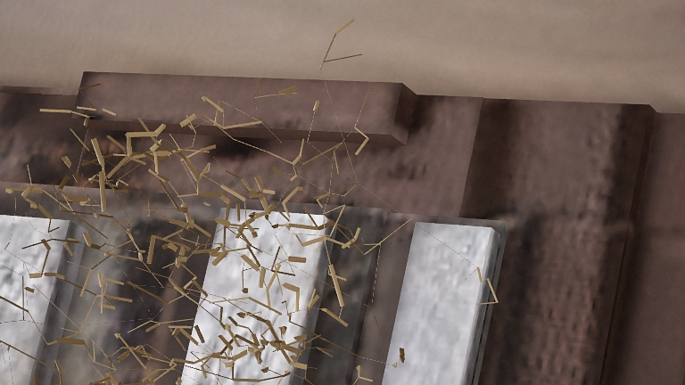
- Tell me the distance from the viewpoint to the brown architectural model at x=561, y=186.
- 677 mm.
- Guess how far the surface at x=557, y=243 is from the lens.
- 671 mm.
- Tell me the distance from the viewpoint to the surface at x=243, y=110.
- 733 mm.
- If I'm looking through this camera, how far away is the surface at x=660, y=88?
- 700 mm.
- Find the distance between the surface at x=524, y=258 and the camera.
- 675 mm.
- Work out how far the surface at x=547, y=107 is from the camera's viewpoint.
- 689 mm.
